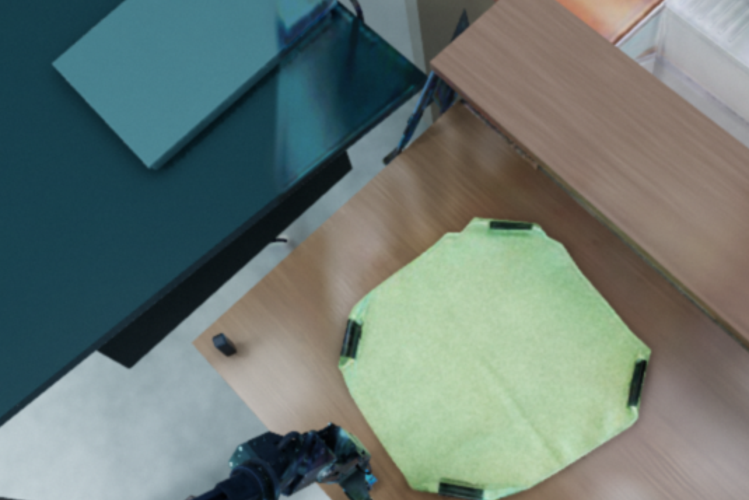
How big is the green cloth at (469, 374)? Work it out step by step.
True span ≈ 31.0 cm
Endpoints: (376, 436), (597, 291)
Apparent span = √((597 − 376)² + (436 − 291)²) = 264 px
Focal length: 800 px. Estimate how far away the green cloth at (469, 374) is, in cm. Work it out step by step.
Depth = focal length × true span ÷ apparent span = 800 × 31.0 ÷ 264 = 93.9 cm
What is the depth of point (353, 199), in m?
1.036
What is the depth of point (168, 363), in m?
1.826
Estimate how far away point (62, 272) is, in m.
1.069
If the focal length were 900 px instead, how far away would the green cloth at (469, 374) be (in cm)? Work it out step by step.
Depth = focal length × true span ÷ apparent span = 900 × 31.0 ÷ 264 = 105.7 cm
